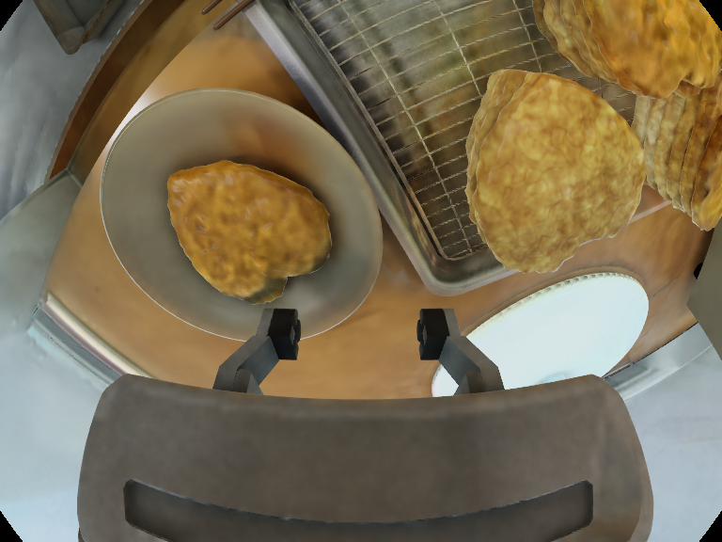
Question: Please estimate how far the point at [495, 155] lies from the heart cake at [583, 186]. Give it in inches. Answer in JSON.
Answer: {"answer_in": 2.5}

Question: Guess how far the point at [358, 429] is from the lens. Give it in inches. Answer in JSON.
Answer: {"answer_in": 3.0}

Question: In terms of distance to the camera, which is greater: the point at [495, 155] or the point at [254, 362]? Answer in JSON.
Answer: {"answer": "point at [495, 155]"}

